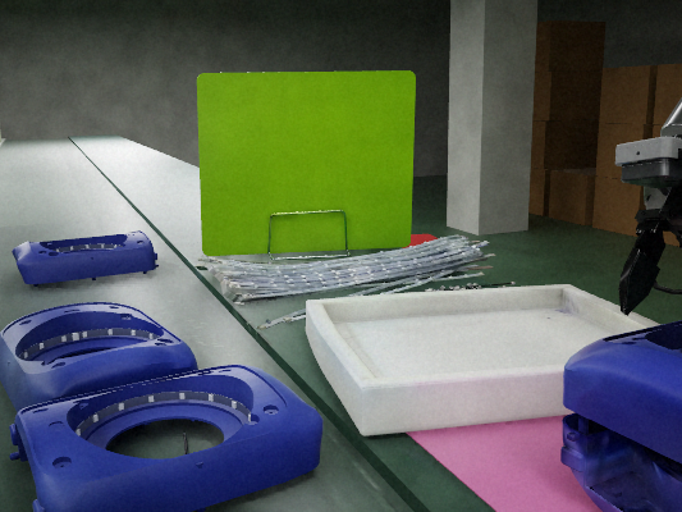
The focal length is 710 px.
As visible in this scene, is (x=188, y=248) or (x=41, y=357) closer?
(x=41, y=357)

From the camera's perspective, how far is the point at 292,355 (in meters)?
0.803

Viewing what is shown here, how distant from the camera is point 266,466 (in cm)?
53.8

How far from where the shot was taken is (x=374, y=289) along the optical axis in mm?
1059

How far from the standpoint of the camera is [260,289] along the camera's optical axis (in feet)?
3.331

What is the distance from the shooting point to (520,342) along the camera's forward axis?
2.547ft

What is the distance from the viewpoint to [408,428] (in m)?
0.604

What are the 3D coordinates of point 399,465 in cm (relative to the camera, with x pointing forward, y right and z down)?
(56.0, 4.7, 16.5)

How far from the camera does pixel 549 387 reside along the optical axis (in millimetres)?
624

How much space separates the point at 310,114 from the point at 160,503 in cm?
89.2

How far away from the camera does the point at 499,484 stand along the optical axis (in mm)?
526

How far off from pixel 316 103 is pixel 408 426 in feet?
2.614

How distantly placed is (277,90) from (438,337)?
64.1 cm

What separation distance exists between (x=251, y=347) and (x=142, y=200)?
1.323 metres

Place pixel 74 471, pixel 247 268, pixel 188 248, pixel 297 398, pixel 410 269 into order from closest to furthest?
1. pixel 74 471
2. pixel 297 398
3. pixel 247 268
4. pixel 410 269
5. pixel 188 248

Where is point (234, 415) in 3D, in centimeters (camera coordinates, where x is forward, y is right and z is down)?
(62.1, -9.3, 14.0)

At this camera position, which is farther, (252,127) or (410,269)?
(252,127)

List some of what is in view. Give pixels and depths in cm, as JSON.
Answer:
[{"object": "lime green panel", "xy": [294, 142], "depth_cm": 128.3}, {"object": "blue housing", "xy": [277, 440], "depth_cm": 54.4}]
